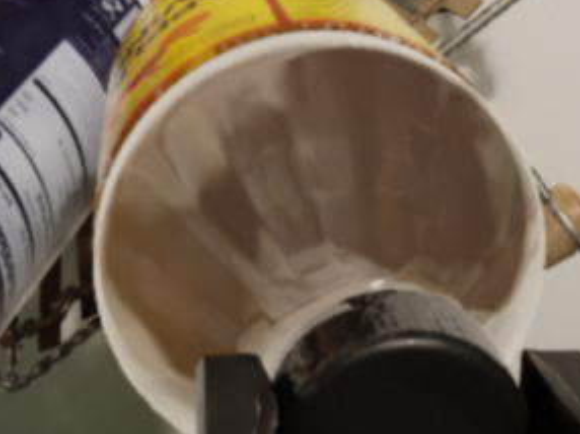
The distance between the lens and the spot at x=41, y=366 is 17.7 in.
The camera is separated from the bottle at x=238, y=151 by 7.4 in.
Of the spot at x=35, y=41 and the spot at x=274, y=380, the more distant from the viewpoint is the spot at x=35, y=41.
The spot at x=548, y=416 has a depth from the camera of 6.1 in.
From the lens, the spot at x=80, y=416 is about 22.4 in away.
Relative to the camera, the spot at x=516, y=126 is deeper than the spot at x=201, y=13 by 11.9 in.
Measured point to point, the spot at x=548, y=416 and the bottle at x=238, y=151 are 2.3 in apart.
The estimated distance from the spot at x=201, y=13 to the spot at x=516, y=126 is 12.6 in.
